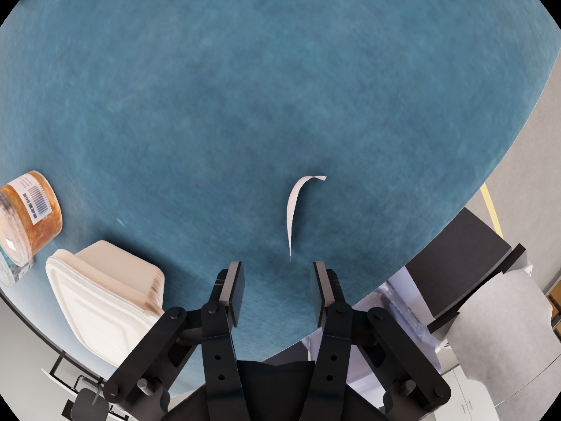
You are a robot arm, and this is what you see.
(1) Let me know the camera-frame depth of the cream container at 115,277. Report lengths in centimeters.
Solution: 15.0 cm
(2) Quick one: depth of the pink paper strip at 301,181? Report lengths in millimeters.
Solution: 147 mm
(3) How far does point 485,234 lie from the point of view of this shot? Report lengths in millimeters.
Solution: 229 mm
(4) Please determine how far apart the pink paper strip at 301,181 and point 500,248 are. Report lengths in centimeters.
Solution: 28.4 cm
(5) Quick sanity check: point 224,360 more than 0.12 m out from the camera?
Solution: No
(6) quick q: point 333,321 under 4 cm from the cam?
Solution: No
